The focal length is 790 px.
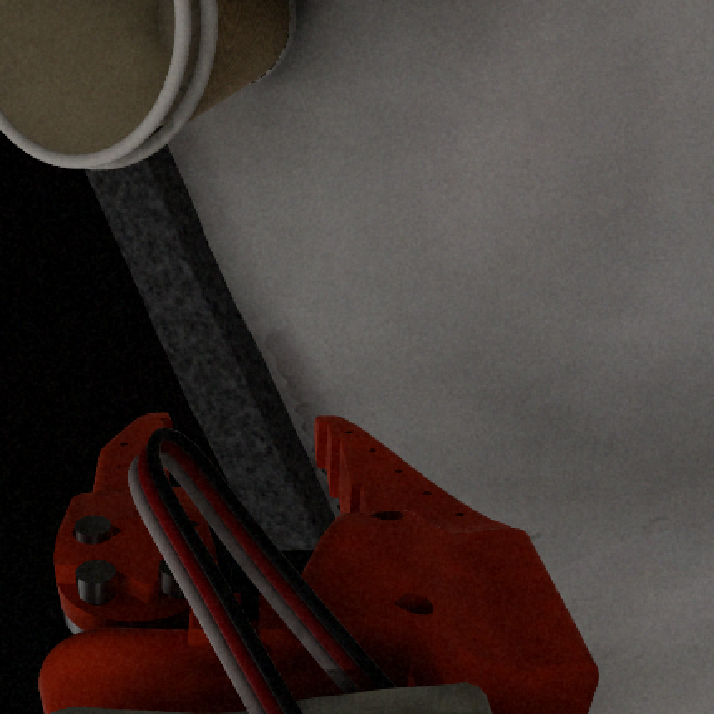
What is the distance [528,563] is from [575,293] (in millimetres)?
176

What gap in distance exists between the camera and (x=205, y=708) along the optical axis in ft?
0.269

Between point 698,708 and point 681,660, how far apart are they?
34 millimetres

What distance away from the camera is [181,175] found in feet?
0.992

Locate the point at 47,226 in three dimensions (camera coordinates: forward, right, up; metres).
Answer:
(1.255, -0.522, 0.208)

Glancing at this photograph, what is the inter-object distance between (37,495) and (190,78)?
1.519m

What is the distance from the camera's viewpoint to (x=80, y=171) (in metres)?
1.188

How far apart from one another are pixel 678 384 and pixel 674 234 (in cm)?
5.4

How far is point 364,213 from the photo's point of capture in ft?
0.929

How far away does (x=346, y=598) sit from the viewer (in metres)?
0.090

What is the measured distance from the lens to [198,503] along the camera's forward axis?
0.081m

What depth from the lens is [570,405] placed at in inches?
11.28

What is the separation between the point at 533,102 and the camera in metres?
0.247

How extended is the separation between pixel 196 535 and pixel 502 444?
239 millimetres

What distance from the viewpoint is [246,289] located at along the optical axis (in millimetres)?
313

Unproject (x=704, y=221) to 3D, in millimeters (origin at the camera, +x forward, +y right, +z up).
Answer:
(245, 116, 39)

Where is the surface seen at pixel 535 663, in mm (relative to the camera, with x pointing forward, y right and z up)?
(90, 22, -37)

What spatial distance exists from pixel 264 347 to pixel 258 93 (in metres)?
0.102
